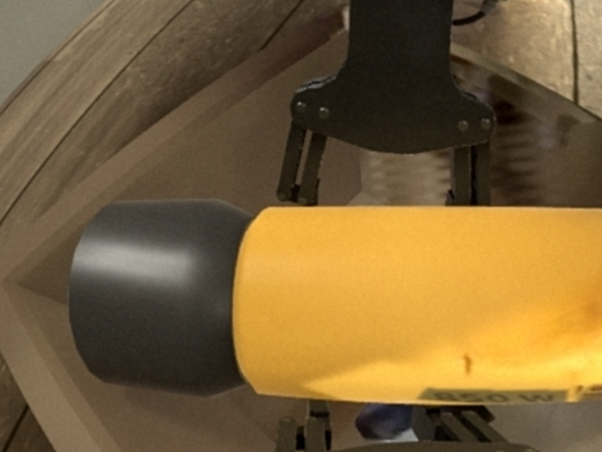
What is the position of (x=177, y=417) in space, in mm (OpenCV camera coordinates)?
(-60, 94, 206)

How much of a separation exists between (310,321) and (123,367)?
7.9 cm

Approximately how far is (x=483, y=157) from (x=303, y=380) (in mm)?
124

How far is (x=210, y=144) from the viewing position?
0.252 m

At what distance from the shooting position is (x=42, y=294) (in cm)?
21.9

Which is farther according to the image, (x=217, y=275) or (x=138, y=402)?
(x=138, y=402)

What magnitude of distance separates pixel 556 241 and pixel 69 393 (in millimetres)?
203

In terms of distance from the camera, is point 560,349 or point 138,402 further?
point 138,402

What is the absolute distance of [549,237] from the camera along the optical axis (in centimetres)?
14.8

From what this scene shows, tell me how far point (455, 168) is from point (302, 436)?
0.132 meters

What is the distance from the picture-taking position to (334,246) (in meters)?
0.158

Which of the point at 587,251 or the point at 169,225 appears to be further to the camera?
the point at 169,225

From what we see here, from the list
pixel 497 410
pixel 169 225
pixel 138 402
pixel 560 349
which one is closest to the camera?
pixel 560 349

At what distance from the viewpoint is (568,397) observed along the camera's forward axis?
148 millimetres

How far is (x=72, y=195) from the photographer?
23.0 centimetres

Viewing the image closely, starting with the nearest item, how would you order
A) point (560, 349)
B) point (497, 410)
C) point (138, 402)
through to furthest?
point (560, 349)
point (138, 402)
point (497, 410)

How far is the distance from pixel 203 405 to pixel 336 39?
0.773ft

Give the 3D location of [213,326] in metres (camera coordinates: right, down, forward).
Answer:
(-0.031, 0.036, 0.157)

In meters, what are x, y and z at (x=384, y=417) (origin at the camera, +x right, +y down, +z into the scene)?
(0.045, 0.101, 0.225)

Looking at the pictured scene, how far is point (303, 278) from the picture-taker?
15.4 centimetres

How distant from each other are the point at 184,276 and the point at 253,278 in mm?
25

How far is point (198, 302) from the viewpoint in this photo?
0.512ft

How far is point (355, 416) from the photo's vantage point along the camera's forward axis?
247 mm
